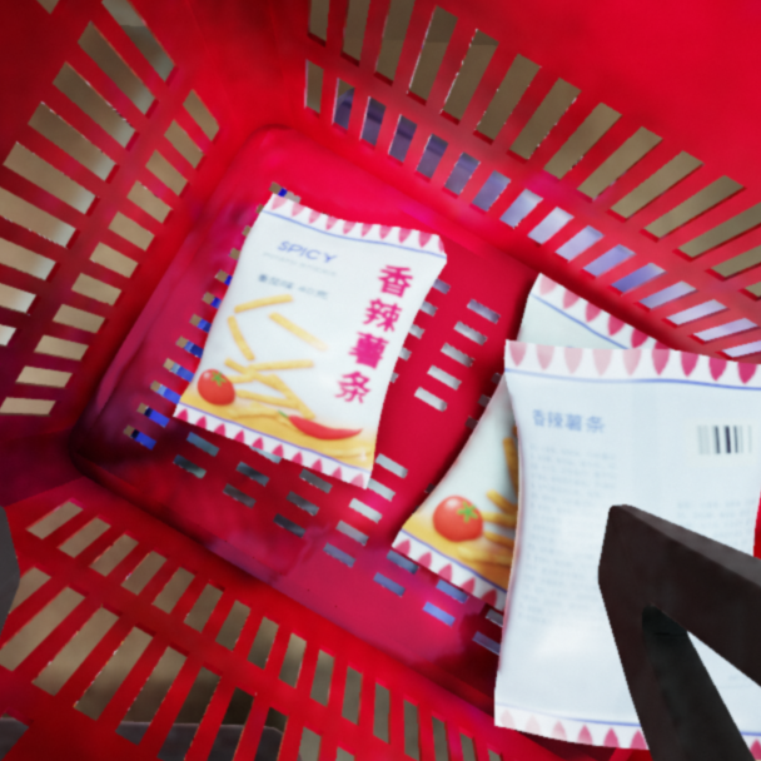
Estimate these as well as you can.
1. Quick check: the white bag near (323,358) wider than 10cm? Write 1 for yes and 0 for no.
0
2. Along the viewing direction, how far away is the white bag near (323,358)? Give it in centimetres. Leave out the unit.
26.0
